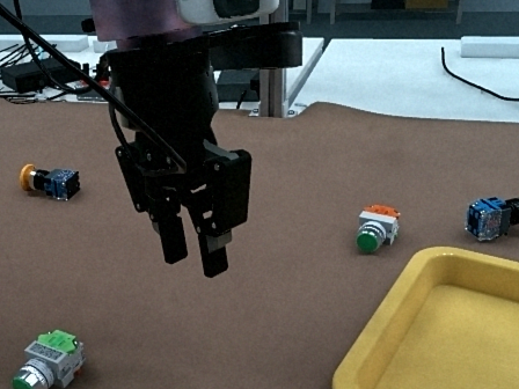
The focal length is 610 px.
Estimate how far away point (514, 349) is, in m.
0.524
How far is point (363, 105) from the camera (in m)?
1.131
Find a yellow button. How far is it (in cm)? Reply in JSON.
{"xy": [55, 188], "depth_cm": 84.5}
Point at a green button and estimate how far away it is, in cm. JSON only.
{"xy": [42, 371], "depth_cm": 50.8}
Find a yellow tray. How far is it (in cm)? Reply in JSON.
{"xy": [454, 352], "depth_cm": 52.6}
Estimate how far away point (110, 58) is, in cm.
42.7
